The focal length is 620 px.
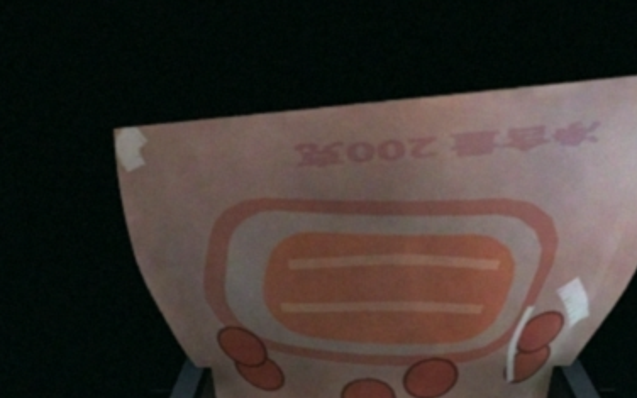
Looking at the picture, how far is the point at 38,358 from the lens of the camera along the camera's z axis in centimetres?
20.5

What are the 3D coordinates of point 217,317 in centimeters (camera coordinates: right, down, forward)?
(-2.1, 2.5, 12.9)

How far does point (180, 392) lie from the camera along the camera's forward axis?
135mm

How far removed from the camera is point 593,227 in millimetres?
114

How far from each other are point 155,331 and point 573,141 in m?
0.145

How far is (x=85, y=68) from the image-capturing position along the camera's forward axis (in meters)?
0.170

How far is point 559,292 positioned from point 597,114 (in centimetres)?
3.8

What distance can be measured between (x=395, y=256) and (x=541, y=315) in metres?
0.036

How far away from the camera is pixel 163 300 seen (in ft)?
0.436

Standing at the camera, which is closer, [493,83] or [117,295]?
[493,83]

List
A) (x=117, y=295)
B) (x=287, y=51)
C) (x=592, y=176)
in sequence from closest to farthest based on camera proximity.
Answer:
(x=592, y=176) → (x=287, y=51) → (x=117, y=295)

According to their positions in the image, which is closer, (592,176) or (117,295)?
(592,176)

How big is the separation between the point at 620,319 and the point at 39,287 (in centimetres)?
18.3

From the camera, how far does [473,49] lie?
0.164m

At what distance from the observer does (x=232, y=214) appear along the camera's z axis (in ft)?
0.373

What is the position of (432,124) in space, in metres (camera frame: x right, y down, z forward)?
(0.019, -0.012, 0.103)

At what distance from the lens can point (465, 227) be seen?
0.109 m

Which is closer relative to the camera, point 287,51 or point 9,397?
point 287,51

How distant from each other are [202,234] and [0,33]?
92 millimetres

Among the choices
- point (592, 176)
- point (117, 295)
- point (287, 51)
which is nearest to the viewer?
point (592, 176)

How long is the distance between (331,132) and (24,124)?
0.358 feet

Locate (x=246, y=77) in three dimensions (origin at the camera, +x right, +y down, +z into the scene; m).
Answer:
(-0.019, -0.032, 0.169)

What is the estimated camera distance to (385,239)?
4.33 inches
